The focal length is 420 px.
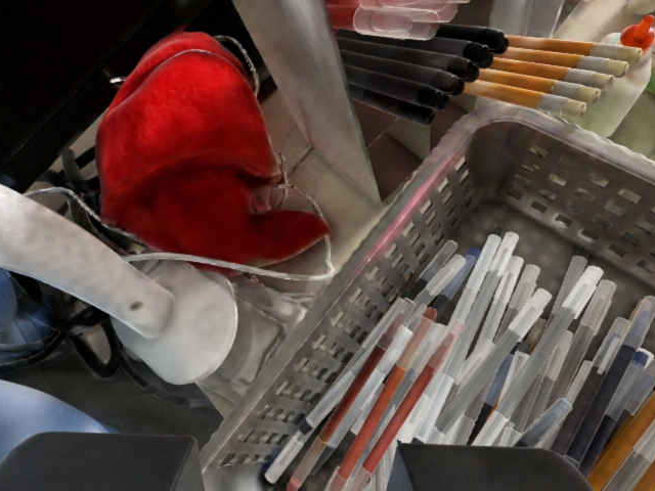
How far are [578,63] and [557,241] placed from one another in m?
0.127

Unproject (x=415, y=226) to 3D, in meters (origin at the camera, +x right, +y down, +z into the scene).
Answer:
(0.051, -0.011, 0.250)

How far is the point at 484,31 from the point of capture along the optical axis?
0.154m

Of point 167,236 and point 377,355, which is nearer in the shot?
point 377,355

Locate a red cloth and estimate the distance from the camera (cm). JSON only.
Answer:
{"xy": [200, 123], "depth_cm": 25.6}

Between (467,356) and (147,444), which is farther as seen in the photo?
(467,356)

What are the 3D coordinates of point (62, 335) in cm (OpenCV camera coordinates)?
(-20.2, 6.8, 30.8)

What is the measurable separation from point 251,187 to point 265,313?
0.303 feet

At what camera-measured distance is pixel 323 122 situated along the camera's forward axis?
256mm

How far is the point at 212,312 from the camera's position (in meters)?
0.236

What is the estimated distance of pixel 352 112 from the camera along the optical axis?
202mm

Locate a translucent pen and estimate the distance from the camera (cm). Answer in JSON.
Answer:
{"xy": [594, 276], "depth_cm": 25.0}

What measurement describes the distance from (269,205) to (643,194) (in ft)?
0.756

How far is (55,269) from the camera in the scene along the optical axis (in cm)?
19.4

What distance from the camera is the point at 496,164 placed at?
0.266 meters

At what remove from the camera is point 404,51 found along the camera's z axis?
0.174 meters

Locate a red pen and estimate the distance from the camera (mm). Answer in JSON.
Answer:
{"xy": [419, 337], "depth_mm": 249}

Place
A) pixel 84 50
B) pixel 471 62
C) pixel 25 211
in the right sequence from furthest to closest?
pixel 84 50, pixel 25 211, pixel 471 62

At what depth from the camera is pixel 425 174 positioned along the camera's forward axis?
0.238 m

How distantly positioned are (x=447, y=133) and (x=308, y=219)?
0.111m
